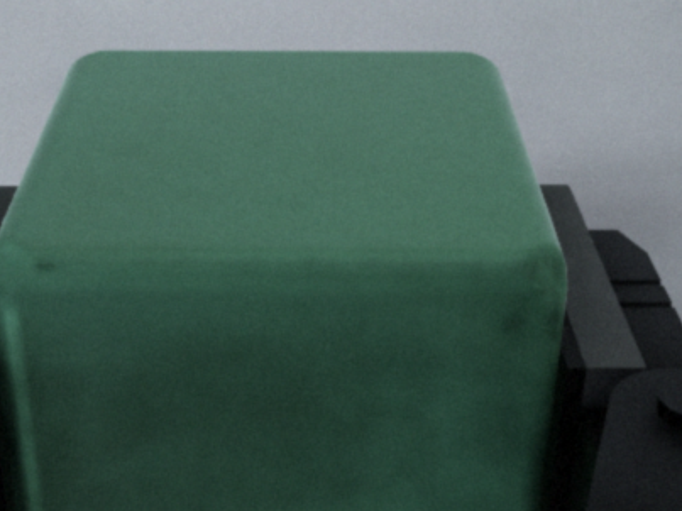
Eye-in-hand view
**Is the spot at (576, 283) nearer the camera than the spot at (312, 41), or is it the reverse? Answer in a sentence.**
The spot at (576, 283) and the spot at (312, 41) differ in depth, and the closer of them is the spot at (576, 283).

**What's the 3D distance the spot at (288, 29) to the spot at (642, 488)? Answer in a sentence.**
From the spot at (288, 29) to the spot at (642, 488) it is 195 mm.

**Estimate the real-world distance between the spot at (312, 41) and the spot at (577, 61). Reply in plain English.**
Straight-line distance, the spot at (312, 41) to the spot at (577, 61): 58 mm.

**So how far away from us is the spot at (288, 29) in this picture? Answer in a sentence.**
The camera is separated from the spot at (288, 29) by 274 mm.

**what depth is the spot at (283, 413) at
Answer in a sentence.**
From the viewpoint of this photo, the spot at (283, 413) is 109 mm away.

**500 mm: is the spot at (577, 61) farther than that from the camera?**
No

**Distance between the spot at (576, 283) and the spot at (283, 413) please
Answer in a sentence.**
The spot at (576, 283) and the spot at (283, 413) are 31 mm apart.

